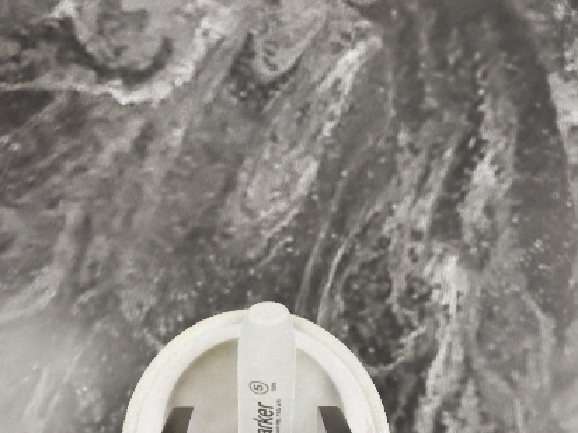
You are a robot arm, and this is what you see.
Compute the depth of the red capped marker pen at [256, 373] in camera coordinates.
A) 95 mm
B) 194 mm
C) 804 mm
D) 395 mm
B) 194 mm
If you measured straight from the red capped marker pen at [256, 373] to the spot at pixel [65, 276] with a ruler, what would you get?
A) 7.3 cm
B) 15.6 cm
B) 15.6 cm
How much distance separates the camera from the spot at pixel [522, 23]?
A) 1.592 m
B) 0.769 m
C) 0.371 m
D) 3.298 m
C) 0.371 m
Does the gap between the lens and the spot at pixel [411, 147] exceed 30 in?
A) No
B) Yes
A) No
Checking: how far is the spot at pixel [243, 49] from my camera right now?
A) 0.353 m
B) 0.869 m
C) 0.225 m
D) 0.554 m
A) 0.353 m
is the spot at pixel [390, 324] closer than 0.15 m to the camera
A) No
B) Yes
A) No
